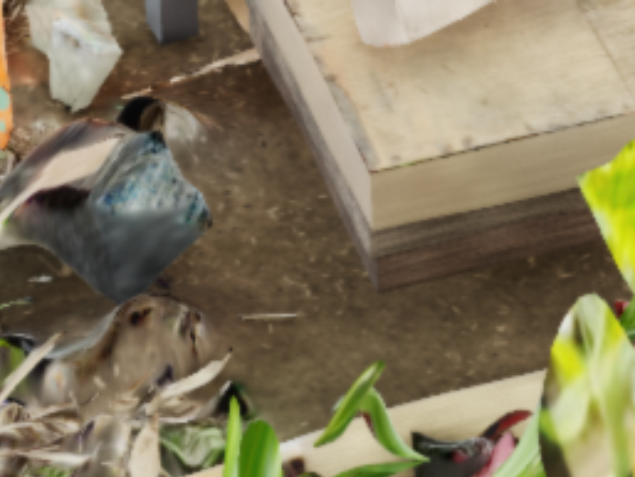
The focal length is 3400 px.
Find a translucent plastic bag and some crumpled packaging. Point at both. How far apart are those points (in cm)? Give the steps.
Translucent plastic bag: pixel (95, 53), depth ≈ 340.1 cm
Crumpled packaging: pixel (122, 238), depth ≈ 314.6 cm
Gap in the image plane ≈ 20.8 cm
Depth gap = 340.1 − 314.6 = 25.5 cm
Straight-line distance = √(gap in the image plane² + depth gap²) = √(20.8² + 25.5²) = 32.9 cm
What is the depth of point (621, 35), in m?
3.117
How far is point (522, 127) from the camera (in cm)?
303.2
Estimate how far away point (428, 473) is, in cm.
301.7
